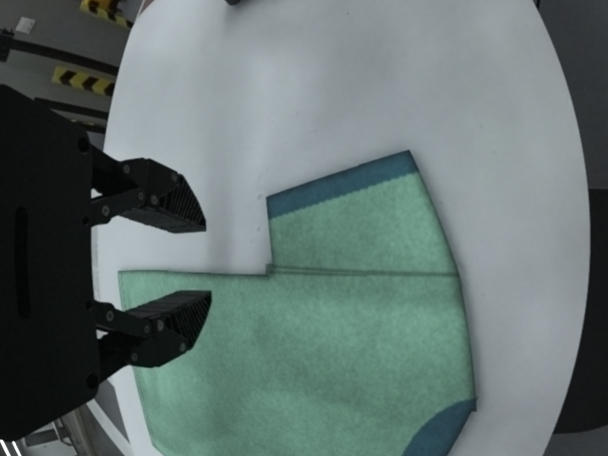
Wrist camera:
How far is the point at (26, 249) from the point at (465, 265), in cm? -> 17.4 cm.
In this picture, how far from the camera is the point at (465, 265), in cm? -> 13.3 cm.
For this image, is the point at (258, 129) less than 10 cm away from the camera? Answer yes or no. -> No.
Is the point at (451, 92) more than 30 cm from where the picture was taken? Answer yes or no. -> No.
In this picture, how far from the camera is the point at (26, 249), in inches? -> 1.8 in.
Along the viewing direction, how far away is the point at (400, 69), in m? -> 0.153 m.
